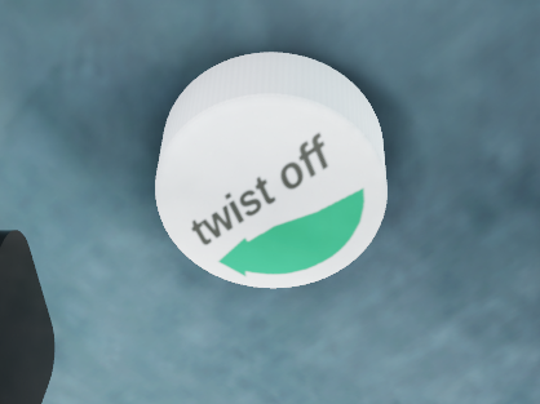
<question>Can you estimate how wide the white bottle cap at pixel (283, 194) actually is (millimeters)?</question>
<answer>30 millimeters</answer>
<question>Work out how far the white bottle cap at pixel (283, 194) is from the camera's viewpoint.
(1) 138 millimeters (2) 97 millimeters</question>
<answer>2</answer>
